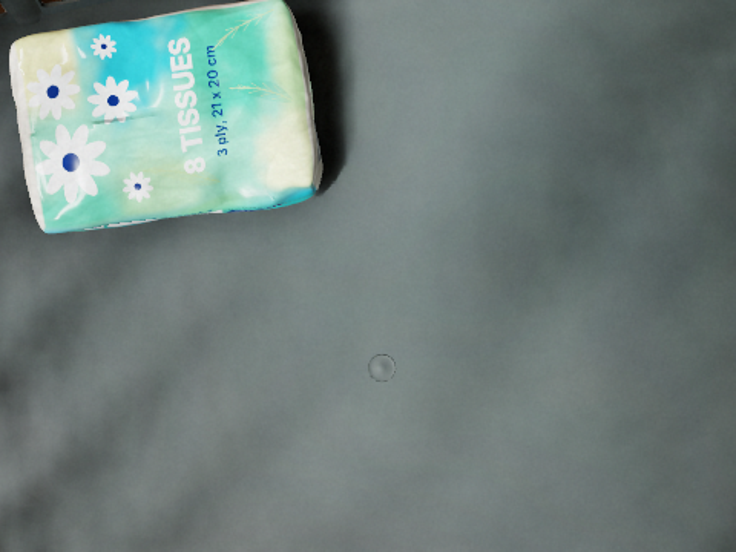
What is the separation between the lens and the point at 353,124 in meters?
0.30

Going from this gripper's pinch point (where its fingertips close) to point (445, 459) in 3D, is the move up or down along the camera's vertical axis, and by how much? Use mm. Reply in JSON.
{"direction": "down", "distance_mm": 42}

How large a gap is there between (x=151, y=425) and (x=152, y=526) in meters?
0.03

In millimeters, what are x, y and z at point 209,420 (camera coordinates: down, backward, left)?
(41, -295, 45)

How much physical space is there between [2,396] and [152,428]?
0.04m

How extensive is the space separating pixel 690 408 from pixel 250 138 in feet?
0.49

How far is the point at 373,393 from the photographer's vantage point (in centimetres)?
30.1

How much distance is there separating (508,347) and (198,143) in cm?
10.6

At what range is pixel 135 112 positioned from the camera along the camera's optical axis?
270 mm

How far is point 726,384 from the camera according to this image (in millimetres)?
311

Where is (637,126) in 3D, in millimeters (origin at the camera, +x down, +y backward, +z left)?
(-44, -313, -79)

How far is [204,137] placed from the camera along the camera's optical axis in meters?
0.27

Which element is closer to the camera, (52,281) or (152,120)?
(152,120)

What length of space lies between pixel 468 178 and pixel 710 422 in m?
0.10

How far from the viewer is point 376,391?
30.1 centimetres

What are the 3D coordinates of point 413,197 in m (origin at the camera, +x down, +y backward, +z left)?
(-0.023, -0.305, -0.013)

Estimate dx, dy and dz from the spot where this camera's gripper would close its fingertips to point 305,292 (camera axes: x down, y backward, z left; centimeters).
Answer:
(-0.5, -19.9, 1.6)

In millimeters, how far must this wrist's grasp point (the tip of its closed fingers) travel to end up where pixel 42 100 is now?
194

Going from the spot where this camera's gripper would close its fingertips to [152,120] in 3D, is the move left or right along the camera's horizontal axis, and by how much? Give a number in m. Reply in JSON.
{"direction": "left", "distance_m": 0.053}

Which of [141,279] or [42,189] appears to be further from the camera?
[141,279]

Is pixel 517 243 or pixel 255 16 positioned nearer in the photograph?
pixel 255 16

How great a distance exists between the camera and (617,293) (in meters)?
0.31

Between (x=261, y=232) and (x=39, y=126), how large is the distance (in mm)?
68

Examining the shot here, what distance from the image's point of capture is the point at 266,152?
27.8 cm

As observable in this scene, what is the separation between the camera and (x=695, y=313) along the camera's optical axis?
1.021ft
